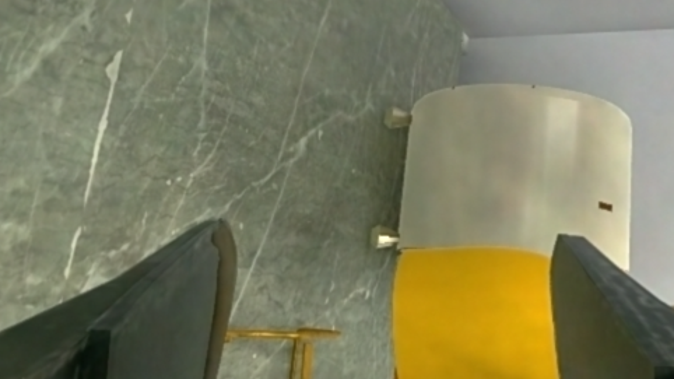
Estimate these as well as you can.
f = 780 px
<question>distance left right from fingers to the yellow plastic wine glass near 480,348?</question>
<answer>My estimate is 3.3 centimetres to the right.</answer>
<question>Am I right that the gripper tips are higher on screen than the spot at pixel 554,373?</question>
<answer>Yes.</answer>
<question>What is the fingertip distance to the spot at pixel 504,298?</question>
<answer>Close to 23.7 centimetres.</answer>
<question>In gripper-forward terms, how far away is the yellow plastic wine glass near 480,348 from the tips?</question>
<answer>7.9 centimetres or so.</answer>
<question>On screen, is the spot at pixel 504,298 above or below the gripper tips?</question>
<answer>The spot at pixel 504,298 appears below the gripper tips in the 2D image.</answer>
